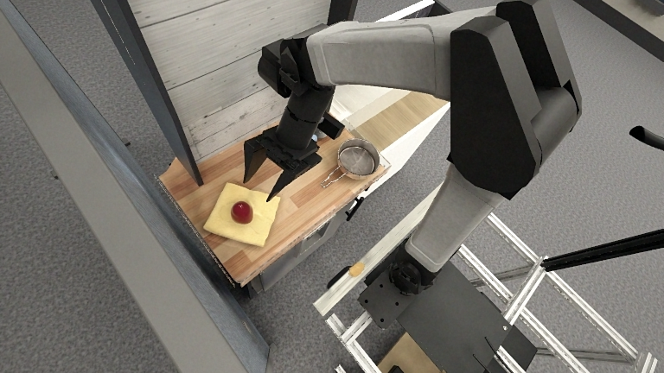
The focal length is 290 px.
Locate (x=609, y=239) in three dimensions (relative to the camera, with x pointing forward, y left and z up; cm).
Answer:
(146.4, -140.1, -26.9)

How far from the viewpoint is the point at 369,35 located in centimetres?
26.6

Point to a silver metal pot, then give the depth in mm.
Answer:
(354, 150), 680 mm

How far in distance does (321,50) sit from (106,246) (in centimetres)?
29.7

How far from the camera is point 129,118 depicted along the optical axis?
50.20 inches

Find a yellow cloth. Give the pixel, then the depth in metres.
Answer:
(225, 227), 0.540 metres

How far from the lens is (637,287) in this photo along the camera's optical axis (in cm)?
136.8

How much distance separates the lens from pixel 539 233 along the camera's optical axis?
1.403m

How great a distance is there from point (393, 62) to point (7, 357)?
1.336m

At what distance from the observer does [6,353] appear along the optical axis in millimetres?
864

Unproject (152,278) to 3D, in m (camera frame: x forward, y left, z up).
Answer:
(0.282, 0.175, -0.090)

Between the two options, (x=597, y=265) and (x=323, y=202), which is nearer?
(x=323, y=202)

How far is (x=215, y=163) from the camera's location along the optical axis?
0.603 meters

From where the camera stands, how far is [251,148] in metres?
0.462

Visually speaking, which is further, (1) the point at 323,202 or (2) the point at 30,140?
(2) the point at 30,140

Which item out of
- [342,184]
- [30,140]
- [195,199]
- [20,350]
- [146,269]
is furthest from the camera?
[30,140]

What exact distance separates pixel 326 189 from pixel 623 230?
1784mm

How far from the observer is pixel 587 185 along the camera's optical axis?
1.604 metres

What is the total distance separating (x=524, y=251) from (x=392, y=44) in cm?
63.2
